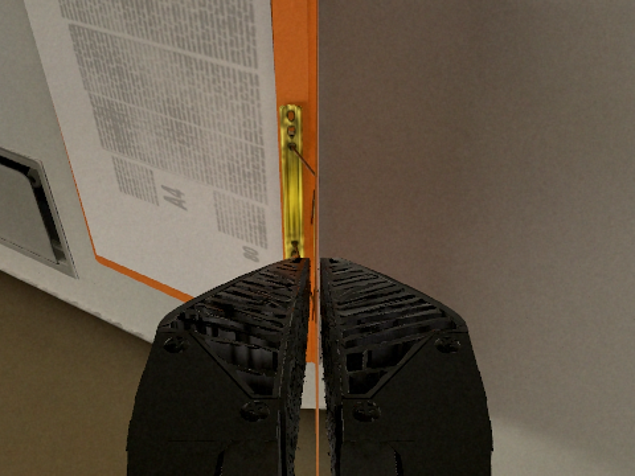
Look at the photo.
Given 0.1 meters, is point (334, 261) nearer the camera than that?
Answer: no
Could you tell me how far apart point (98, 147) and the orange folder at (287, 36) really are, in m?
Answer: Just about 0.226 meters.
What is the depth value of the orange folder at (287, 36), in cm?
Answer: The depth is 39.6 centimeters.
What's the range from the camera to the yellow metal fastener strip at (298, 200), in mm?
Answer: Approximately 466 millimeters.
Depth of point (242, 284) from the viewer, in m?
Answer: It's about 0.157 meters away.
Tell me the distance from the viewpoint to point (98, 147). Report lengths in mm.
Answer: I'd say 557 millimeters.
